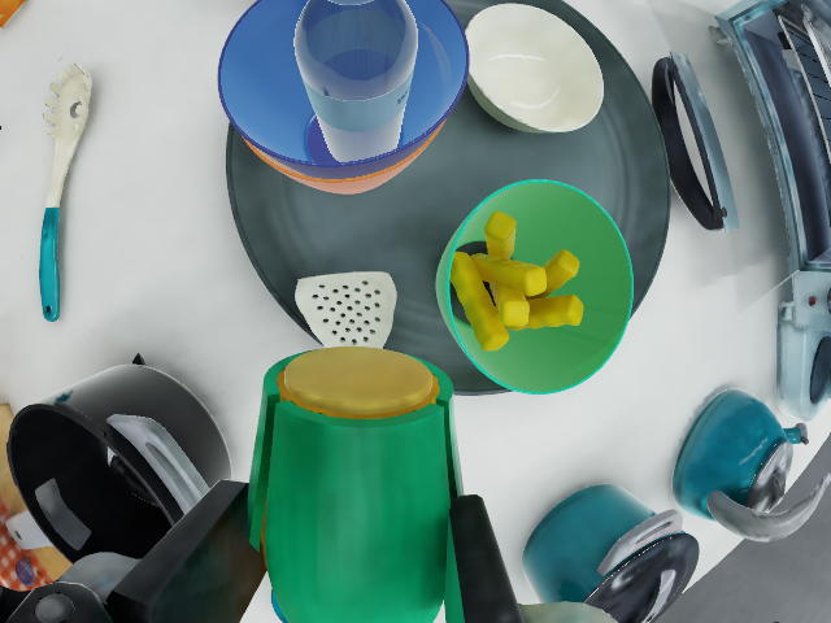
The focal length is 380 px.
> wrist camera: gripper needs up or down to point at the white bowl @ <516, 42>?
up
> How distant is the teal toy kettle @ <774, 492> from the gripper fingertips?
about 34.0 cm
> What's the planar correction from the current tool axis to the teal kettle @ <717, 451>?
25.0 cm right, 7.7 cm down
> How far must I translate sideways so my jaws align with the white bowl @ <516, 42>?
7.3 cm right
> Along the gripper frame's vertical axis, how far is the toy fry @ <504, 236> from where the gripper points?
6.7 cm up
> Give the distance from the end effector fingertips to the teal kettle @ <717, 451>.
about 30.0 cm
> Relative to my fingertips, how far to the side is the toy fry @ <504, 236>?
4.9 cm right
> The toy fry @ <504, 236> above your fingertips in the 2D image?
yes
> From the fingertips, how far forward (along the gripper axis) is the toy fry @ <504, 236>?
about 8.8 cm
